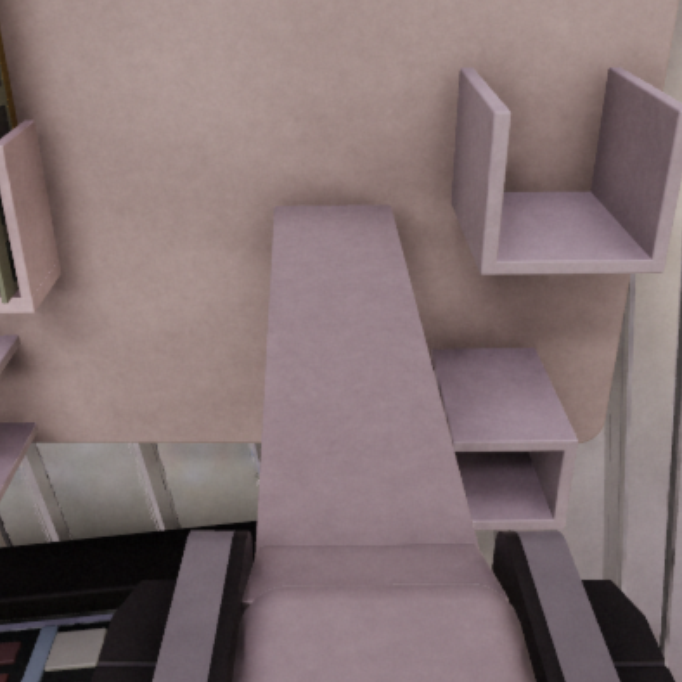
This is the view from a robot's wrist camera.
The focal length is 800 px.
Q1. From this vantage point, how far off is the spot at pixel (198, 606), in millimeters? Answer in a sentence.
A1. Measured from the camera, the spot at pixel (198, 606) is 82 millimeters away.

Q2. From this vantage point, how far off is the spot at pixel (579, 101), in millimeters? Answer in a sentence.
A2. Measured from the camera, the spot at pixel (579, 101) is 186 millimeters away.

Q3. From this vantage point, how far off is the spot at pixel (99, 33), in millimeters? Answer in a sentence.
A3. Measured from the camera, the spot at pixel (99, 33) is 176 millimeters away.

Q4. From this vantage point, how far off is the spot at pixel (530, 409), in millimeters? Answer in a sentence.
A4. Measured from the camera, the spot at pixel (530, 409) is 196 millimeters away.

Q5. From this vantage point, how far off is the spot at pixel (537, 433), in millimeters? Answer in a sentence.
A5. Measured from the camera, the spot at pixel (537, 433) is 187 millimeters away.

